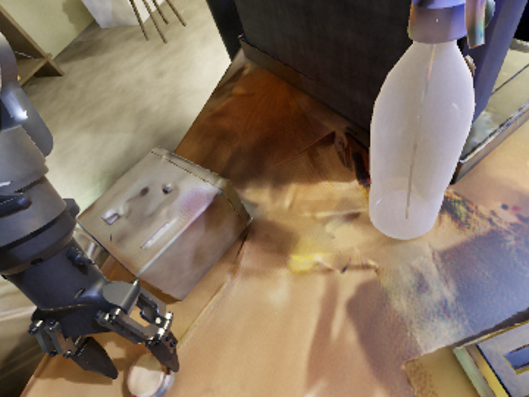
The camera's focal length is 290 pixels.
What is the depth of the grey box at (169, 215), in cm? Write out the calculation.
Real size: about 14.2 cm
Edges: (122, 265), (211, 172)
Size in the image = sqrt((211 - 122)^2 + (265 - 172)^2) = 129 px
Distance = focal length * real size / size in the image = 290 * 14.2 / 129 = 31.9 cm
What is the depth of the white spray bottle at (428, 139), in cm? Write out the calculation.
Real size: about 7.3 cm
Edges: (370, 126), (462, 147)
Size in the image = sqrt((462 - 370)^2 + (147 - 126)^2) = 94 px
Distance = focal length * real size / size in the image = 290 * 7.3 / 94 = 22.5 cm
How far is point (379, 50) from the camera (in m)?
0.331
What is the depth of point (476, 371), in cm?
24.9
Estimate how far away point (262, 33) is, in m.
0.537
